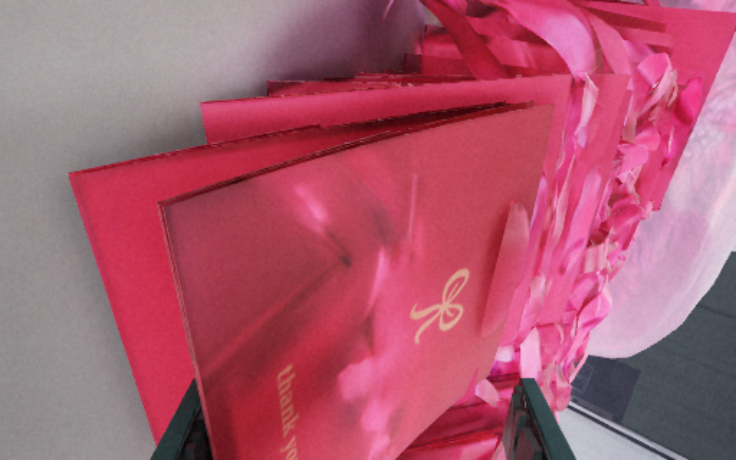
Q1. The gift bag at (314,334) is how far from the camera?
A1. about 118mm

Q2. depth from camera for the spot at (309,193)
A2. about 101mm

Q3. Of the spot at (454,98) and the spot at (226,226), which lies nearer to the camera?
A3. the spot at (226,226)

